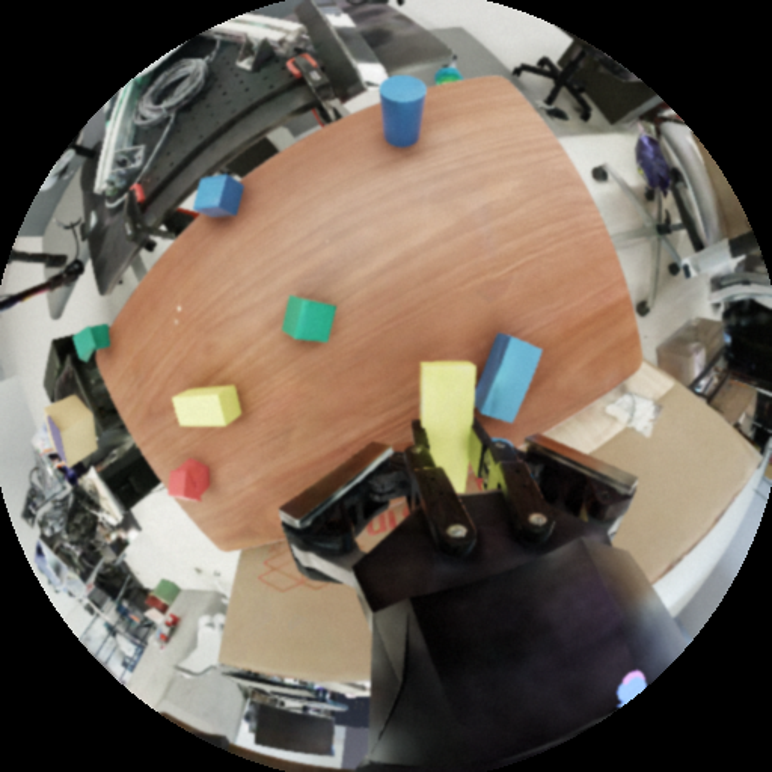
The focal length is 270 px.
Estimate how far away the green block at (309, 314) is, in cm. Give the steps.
Physical size ~ 2.9 cm
Opposite edges: (303, 339), (313, 300)
Size in pixels = sqrt((313 - 303)**2 + (339 - 300)**2) = 40 px
Depth = focal length * physical size / size in pixels = 270 * 2.9 / 40 = 19.6 cm
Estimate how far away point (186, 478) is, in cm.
21.7
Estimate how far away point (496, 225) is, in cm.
17.8
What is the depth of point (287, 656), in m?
0.162
